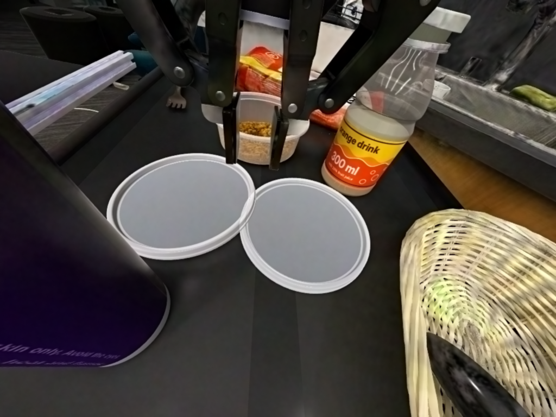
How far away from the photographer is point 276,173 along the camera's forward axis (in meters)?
0.221

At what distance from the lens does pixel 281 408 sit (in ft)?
0.327

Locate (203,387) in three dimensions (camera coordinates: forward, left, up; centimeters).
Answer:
(10.0, 3.9, -9.5)

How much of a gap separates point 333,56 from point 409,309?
39.8cm

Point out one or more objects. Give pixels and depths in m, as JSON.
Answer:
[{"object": "yellow green sponge", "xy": [524, 92], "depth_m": 0.555}, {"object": "round lid", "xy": [181, 203], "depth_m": 0.163}]

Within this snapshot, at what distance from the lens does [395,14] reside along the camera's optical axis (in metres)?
0.075

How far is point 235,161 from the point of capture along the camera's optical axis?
0.420ft

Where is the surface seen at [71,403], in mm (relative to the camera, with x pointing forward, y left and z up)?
(90, 98, -92)

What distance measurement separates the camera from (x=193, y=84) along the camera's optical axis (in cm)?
9.6

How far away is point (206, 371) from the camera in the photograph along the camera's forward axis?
0.342 feet

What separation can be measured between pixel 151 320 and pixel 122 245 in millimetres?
48

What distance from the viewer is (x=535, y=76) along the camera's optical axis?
0.612m

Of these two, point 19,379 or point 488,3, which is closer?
point 19,379

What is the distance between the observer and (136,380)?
0.321 ft

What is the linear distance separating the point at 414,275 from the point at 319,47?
15.44 inches

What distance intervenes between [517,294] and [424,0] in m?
0.204

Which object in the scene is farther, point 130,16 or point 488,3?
point 488,3

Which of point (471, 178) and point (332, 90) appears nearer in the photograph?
point (332, 90)
